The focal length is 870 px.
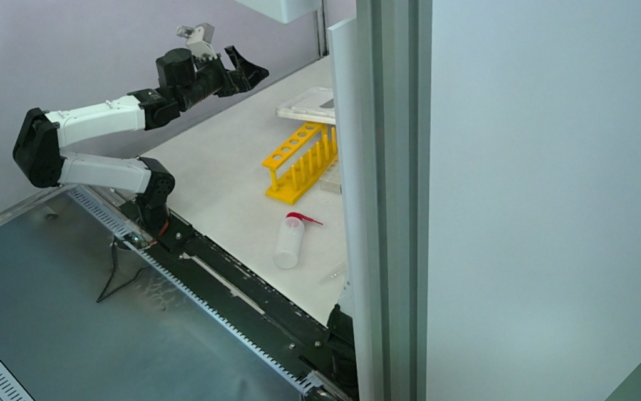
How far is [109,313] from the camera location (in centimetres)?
170.0

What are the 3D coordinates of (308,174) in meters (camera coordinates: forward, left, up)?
(1.985, 0.027, 0.060)

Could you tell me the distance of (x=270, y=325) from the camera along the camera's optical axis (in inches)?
64.90

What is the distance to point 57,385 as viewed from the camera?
157.0 cm

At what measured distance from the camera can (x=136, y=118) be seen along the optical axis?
1.70 m

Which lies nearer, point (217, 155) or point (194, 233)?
point (194, 233)

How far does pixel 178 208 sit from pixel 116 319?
0.34 meters

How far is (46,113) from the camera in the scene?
5.377ft

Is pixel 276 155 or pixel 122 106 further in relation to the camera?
pixel 276 155

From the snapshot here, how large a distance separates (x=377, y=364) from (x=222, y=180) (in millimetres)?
1199

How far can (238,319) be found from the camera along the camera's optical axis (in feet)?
5.46

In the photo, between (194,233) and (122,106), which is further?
(194,233)

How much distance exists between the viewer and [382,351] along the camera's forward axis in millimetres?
849

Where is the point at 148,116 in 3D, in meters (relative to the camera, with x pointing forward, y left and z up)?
(1.711, 0.341, 0.166)

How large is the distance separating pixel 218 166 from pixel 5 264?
525mm

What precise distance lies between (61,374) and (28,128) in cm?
46.3

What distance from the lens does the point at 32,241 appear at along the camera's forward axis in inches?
74.06
